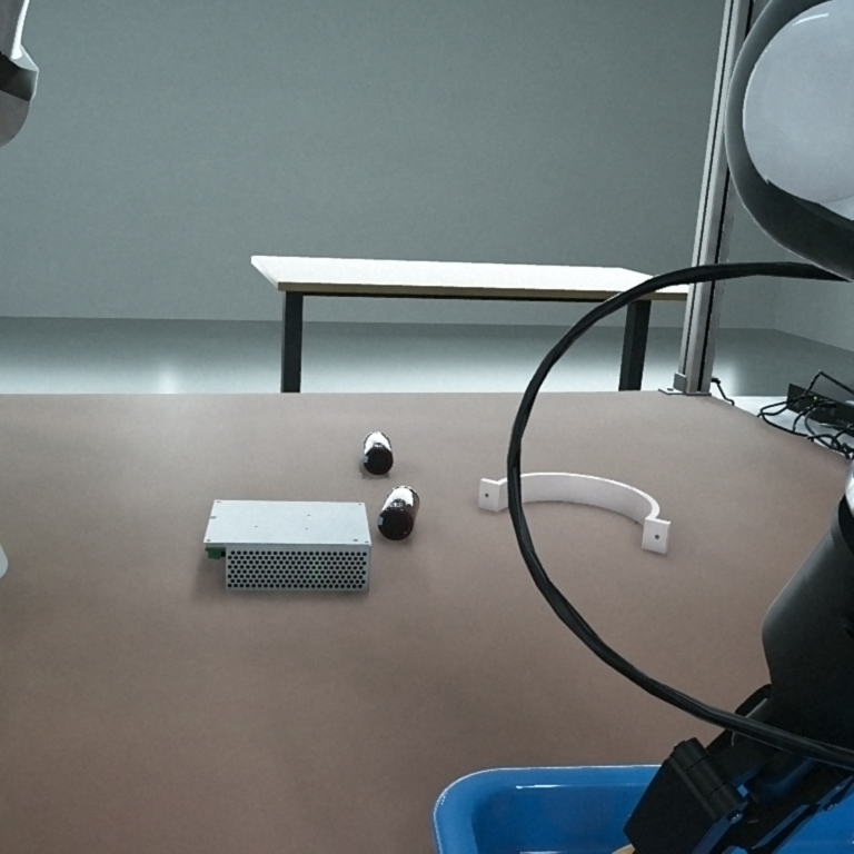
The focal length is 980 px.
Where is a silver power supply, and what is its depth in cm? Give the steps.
Pixel: (296, 548)
Endpoints: (205, 545), (371, 546)
Size in pixels = √((371 − 205)² + (546 − 545)²) = 166 px
Real size ≈ 12.7 cm
Distance = focal length × real size ÷ size in pixels = 980 × 12.7 ÷ 166 = 75.0 cm
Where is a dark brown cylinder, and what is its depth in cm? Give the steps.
Pixel: (389, 525)
Endpoints: (382, 508), (415, 519)
Size in pixels = √((415 − 382)² + (519 − 508)²) = 35 px
Real size ≈ 3.1 cm
Distance = focal length × real size ÷ size in pixels = 980 × 3.1 ÷ 35 = 86.8 cm
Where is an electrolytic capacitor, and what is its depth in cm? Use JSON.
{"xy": [371, 447], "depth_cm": 105.2}
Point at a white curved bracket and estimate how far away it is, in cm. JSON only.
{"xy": [634, 502], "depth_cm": 97.1}
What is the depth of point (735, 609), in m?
0.781
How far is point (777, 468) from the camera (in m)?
1.181
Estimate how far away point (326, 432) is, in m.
1.218
